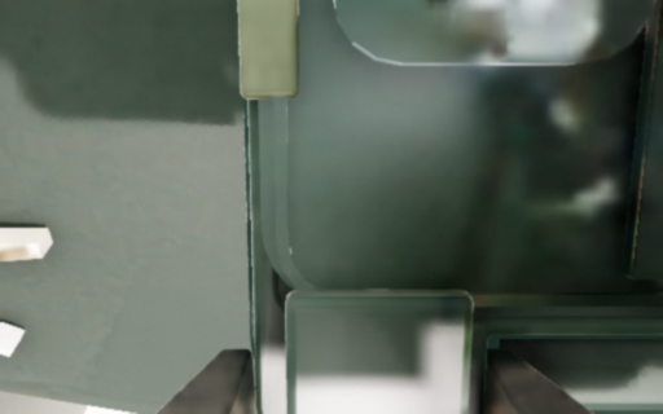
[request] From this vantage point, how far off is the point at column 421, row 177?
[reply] 2.6 inches
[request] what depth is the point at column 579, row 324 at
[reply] 2.8 inches
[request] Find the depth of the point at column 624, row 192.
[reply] 2.7 inches
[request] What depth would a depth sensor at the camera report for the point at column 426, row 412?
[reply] 2.8 inches
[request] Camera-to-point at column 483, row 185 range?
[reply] 2.6 inches
